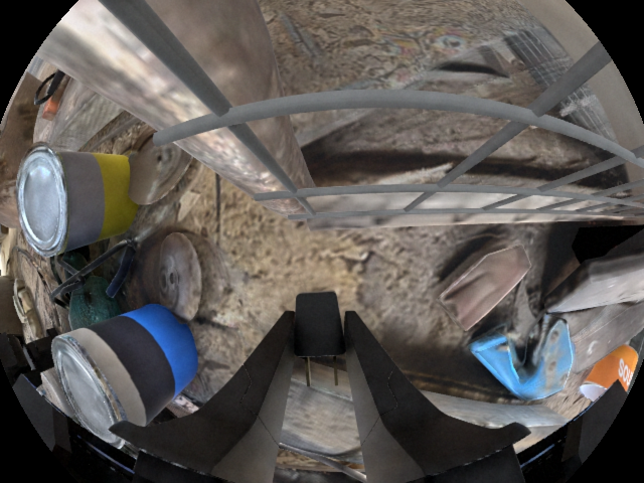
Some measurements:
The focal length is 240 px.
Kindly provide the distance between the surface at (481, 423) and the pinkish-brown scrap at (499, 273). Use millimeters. ~131 mm
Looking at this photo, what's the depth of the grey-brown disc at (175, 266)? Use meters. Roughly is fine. Depth: 0.19 m.
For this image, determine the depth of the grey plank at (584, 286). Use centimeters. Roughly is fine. It's about 10 cm away.
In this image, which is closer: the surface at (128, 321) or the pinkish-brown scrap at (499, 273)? The surface at (128, 321) sits closer.
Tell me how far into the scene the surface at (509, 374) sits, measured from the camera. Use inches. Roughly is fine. Somewhere near 6 in.
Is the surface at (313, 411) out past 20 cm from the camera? No
